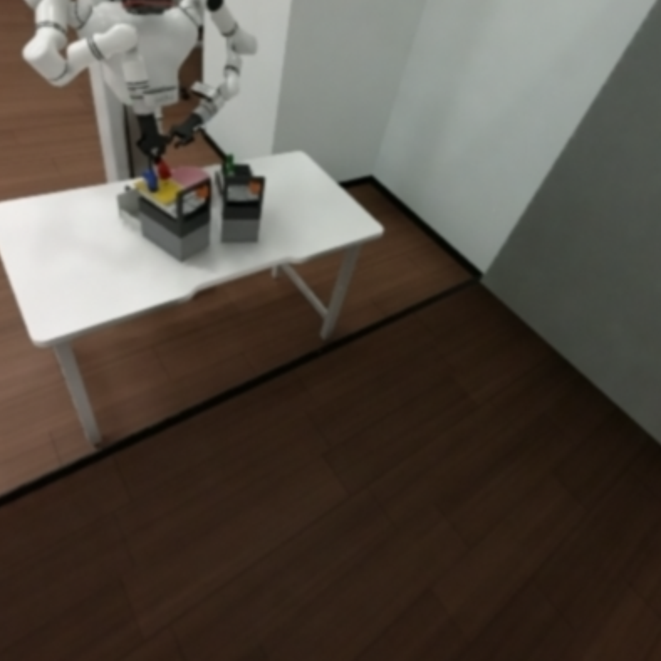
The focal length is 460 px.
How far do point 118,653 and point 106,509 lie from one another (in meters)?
0.42

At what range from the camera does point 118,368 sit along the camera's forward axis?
77.36 inches

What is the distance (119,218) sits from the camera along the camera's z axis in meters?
1.47

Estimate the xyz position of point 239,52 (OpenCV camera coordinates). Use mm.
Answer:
(-350, -1060, 1658)

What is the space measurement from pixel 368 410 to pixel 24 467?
133.1cm

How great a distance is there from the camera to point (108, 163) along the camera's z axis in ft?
6.07

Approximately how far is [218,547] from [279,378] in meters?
0.72

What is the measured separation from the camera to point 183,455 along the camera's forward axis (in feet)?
5.90

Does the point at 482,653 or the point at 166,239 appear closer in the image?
the point at 166,239

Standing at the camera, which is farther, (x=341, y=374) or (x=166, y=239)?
(x=341, y=374)

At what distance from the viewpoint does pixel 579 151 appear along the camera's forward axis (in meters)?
2.09

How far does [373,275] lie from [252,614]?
5.715 ft

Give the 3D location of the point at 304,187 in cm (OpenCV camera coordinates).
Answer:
(-10.7, -58.4, 180.9)

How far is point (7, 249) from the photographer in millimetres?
1302

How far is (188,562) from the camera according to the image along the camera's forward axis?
62.52 inches

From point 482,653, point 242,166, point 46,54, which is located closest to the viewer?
point 46,54

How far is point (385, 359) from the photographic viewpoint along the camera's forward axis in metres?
2.30
